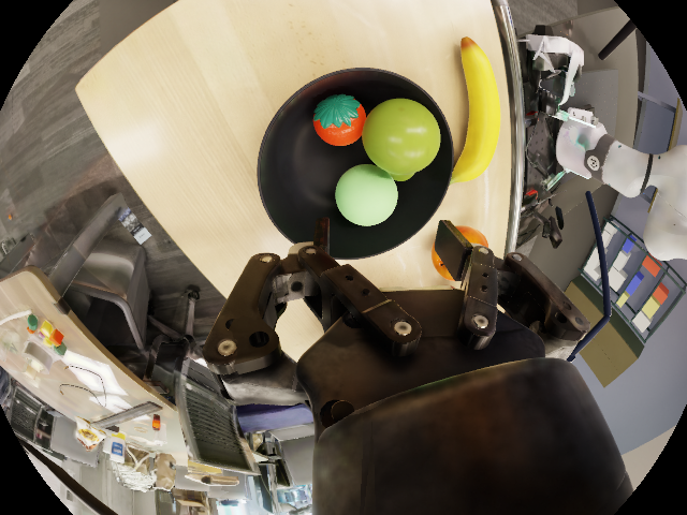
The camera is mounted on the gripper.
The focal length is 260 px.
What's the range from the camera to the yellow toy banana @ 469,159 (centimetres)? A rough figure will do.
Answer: Around 26 cm.
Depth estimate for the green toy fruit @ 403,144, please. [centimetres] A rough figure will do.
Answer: Around 17 cm.
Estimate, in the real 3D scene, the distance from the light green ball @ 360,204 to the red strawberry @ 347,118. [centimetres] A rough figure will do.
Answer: Around 7 cm.
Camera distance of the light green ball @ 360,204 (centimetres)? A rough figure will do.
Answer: Around 22 cm.
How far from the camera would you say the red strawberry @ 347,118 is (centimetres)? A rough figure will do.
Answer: Around 18 cm.
